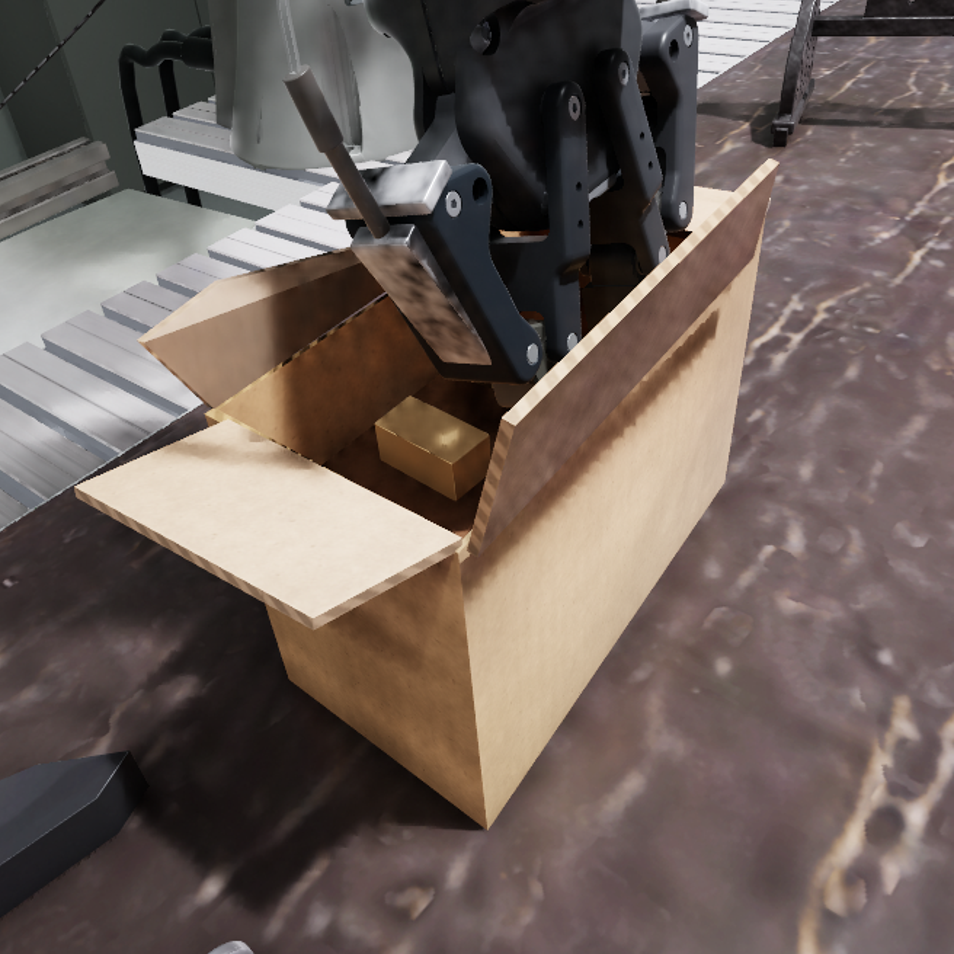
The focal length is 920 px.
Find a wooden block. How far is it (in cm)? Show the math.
Location: (423, 426)
Endpoints: (416, 479), (448, 414)
Span in pixels = √((448 - 416)² + (479 - 414)²) = 72 px
Real span ≈ 2.3 cm
Distance = focal length · real span / span in pixels = 920 · 2.3 / 72 = 29.4 cm
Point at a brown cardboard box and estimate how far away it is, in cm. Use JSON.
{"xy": [596, 463], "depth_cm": 25.7}
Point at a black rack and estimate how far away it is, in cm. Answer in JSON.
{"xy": [927, 19], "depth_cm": 58.7}
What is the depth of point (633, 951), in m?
0.25
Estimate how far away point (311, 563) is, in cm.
19.5
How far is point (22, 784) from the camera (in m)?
0.29
